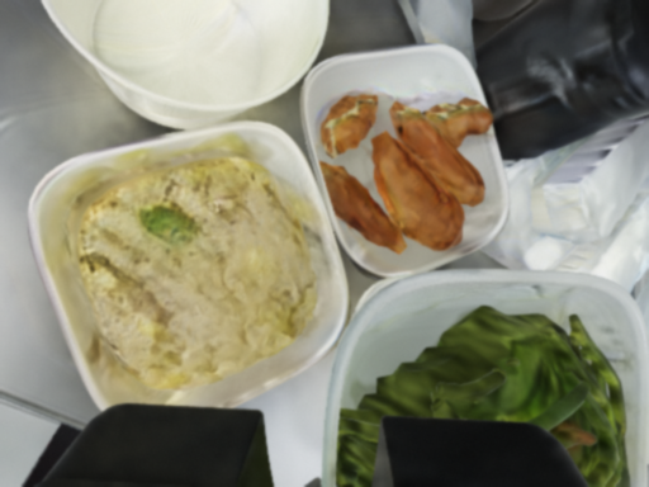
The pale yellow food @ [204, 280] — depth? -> 0.213 metres
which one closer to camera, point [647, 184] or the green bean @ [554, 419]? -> the green bean @ [554, 419]
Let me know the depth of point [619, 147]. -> 0.307 metres
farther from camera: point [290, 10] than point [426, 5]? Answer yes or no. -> no
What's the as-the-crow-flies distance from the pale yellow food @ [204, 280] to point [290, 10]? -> 0.172 metres
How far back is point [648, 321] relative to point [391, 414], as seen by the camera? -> 0.257 metres
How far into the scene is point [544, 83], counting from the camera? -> 0.264 metres
